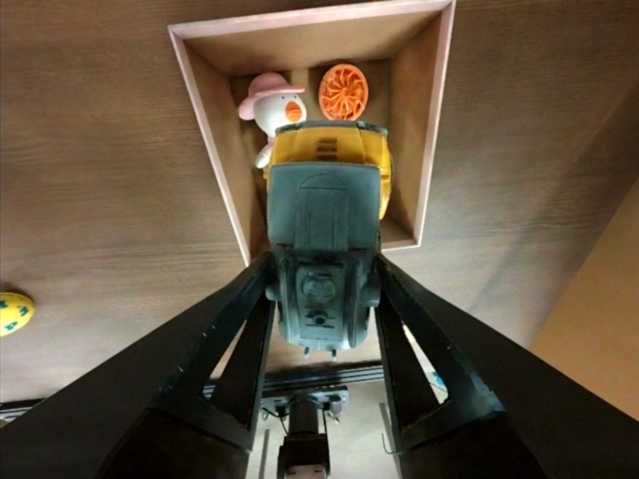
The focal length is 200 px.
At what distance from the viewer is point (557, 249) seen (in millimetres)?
351

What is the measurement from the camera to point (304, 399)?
1.366 ft

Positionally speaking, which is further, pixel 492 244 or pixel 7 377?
pixel 7 377

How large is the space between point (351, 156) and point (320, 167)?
0.069 feet

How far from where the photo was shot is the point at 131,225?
0.28 m

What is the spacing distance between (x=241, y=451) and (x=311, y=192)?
0.09m

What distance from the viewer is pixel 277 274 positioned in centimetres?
8.2

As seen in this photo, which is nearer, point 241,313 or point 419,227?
point 241,313

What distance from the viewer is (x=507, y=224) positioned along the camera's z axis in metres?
0.32

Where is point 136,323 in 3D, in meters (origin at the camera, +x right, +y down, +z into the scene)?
(-0.343, 0.159, 0.370)

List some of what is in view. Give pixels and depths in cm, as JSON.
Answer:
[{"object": "orange round slotted toy", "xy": [344, 87], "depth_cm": 19.5}]

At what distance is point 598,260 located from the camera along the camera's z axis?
0.35 metres

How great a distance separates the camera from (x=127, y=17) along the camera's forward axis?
0.628 ft

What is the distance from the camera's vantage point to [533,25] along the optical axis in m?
0.21

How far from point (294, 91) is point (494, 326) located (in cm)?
58.4

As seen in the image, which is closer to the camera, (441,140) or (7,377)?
(441,140)

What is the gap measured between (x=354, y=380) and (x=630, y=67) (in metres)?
0.67

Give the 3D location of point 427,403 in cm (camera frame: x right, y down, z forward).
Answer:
(3.8, 5.8, 6.9)
